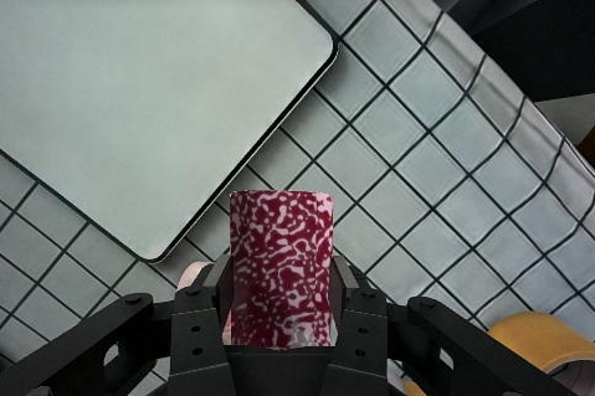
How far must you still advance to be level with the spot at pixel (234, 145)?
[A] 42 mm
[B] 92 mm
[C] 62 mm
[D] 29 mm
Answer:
B
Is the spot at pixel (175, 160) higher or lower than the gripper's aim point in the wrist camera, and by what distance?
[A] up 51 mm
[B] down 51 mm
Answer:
A
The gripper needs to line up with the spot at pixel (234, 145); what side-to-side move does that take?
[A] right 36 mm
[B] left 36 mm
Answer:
B
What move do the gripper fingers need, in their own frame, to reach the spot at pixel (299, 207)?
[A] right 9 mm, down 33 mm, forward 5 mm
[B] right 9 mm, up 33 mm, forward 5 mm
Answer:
B
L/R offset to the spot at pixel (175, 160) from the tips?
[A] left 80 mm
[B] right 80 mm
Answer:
A
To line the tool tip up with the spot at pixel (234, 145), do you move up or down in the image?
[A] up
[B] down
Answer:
A
